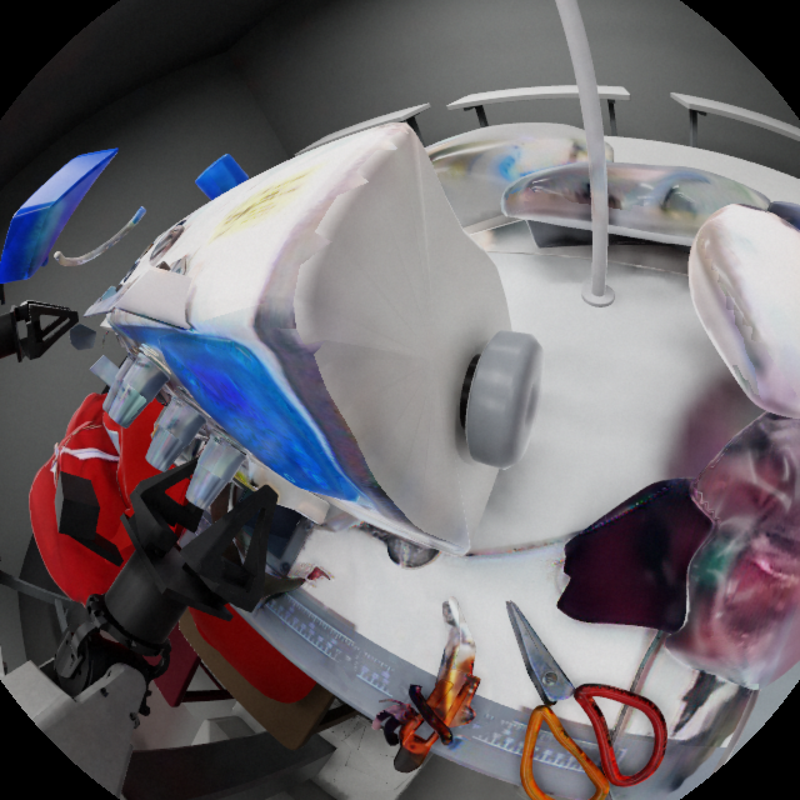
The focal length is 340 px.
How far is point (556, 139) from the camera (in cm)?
38.3
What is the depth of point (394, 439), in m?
0.10
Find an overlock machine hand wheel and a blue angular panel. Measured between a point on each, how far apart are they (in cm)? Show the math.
Overlock machine hand wheel: at (490, 439), depth ~ 13.3 cm
Blue angular panel: at (96, 170), depth ~ 9.4 cm
Gap in the image plane ~ 23.8 cm
Depth gap = 13.3 - 9.4 = 3.9 cm
Straight-line distance = sqrt(gap in the image plane**2 + depth gap**2) = sqrt(23.8**2 + 3.9**2) = 24.1 cm
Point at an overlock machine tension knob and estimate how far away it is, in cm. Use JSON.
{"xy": [131, 395], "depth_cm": 14.3}
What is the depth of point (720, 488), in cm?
12.9
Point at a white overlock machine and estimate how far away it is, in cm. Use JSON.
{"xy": [284, 290], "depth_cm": 6.2}
